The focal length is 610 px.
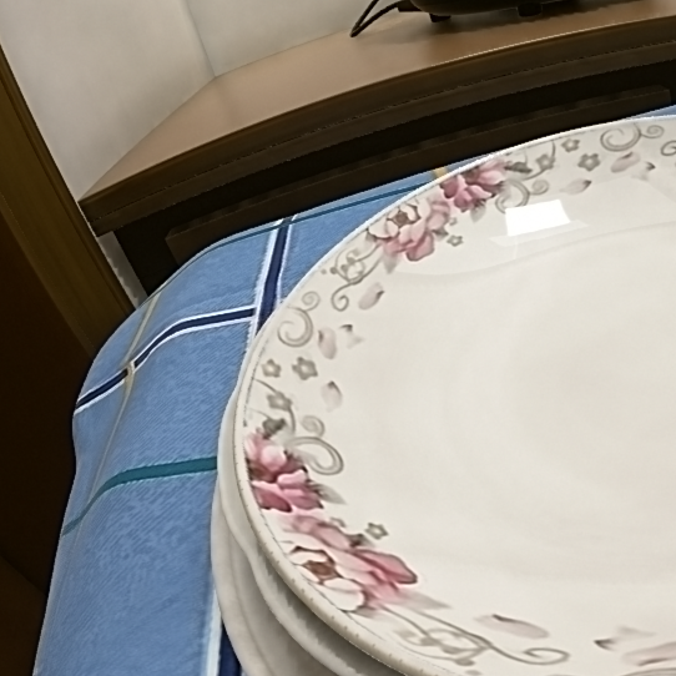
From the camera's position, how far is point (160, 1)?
56.8 centimetres

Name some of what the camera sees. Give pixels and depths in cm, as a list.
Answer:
- white round dish (615,358): 12.9 cm

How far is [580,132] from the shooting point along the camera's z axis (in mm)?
176

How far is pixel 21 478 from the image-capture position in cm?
39.4

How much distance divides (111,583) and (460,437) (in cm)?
10.4

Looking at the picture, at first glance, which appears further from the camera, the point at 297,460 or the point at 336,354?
the point at 336,354

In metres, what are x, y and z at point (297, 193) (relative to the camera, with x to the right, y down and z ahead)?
(-0.026, -0.087, 0.364)

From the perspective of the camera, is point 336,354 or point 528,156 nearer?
point 336,354

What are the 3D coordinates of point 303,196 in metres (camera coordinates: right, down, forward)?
(-0.022, -0.085, 0.365)

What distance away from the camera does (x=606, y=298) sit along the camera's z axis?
0.483ft

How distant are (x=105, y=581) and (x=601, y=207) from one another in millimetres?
180

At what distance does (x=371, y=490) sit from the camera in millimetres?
114

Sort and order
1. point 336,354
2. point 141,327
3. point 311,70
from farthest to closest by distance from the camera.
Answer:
1. point 311,70
2. point 141,327
3. point 336,354

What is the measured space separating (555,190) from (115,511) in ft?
0.550

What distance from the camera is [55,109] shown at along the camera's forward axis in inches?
13.94

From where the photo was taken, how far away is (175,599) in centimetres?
14.1

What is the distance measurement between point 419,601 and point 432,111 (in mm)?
301

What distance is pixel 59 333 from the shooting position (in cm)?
32.0
